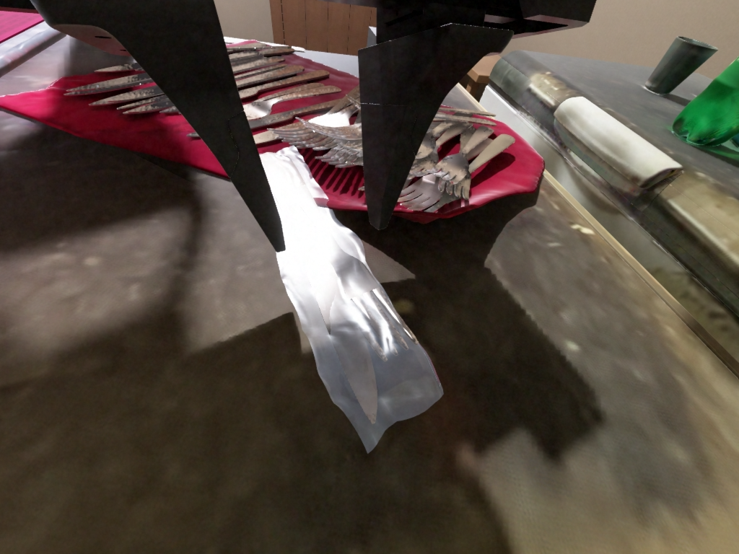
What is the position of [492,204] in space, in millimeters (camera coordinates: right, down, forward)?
(92, -54, 203)

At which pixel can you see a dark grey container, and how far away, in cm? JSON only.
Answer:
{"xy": [672, 73], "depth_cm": 46.7}

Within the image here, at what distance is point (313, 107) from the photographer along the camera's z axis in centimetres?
24.7

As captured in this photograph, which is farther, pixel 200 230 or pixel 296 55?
pixel 296 55

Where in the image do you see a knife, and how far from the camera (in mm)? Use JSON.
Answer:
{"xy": [268, 75], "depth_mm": 272}

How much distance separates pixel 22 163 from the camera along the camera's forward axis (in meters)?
0.16

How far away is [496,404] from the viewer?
11.3cm

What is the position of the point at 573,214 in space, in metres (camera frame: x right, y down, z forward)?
(0.158, -0.049, 0.210)

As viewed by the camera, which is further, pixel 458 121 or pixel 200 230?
pixel 458 121

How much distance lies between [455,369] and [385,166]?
92 mm

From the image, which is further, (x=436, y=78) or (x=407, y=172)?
(x=407, y=172)

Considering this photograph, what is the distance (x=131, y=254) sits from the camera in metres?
0.13

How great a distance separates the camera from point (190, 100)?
0.222ft

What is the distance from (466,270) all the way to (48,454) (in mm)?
182

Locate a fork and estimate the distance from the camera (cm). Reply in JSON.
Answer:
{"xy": [498, 148], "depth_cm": 23.0}

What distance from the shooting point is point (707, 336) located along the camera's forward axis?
0.498 feet

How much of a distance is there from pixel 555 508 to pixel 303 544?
85 millimetres

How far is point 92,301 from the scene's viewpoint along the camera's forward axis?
11.5 cm

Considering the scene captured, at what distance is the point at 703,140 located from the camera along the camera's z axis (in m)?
0.36

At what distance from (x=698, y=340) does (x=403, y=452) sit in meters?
0.18
